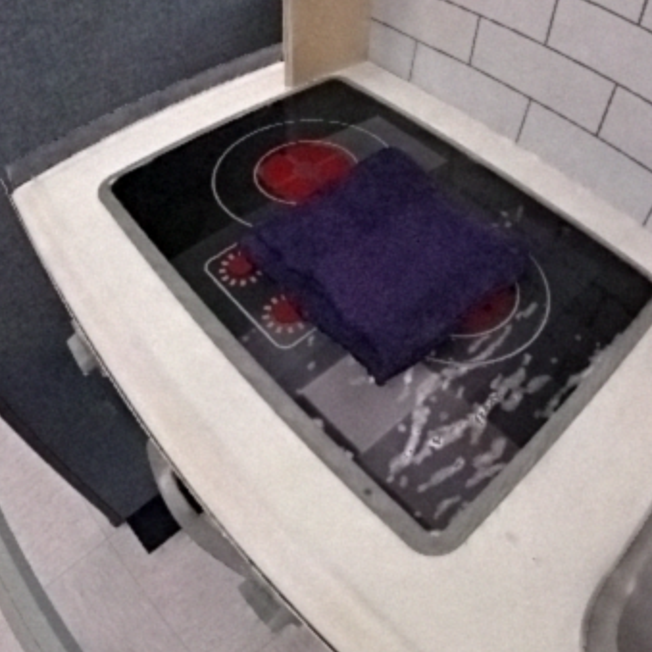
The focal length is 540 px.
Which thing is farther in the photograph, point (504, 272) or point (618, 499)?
point (504, 272)

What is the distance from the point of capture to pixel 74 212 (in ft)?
0.954

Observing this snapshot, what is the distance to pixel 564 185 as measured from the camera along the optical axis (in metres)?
0.297

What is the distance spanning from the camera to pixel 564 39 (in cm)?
25.2

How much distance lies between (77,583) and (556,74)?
0.952 metres

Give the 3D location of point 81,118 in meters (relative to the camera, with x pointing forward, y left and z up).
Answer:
(0.445, 0.231, 0.187)

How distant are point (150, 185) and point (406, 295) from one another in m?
0.167

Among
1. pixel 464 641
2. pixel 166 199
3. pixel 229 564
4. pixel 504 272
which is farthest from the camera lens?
pixel 229 564

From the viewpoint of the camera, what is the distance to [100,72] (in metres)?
0.429

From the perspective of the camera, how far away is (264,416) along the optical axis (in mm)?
213

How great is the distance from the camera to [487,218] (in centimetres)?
27.3

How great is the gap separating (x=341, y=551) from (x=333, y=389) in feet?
0.209

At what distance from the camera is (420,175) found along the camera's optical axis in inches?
10.56

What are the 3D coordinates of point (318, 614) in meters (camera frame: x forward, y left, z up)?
(0.167, 0.006, -0.097)

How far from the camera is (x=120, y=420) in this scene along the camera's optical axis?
71.1 cm

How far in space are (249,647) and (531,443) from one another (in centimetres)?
72.4

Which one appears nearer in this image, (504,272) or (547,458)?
(547,458)

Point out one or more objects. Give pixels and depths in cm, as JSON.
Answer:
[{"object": "purple cloth", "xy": [418, 283], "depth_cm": 22.6}]
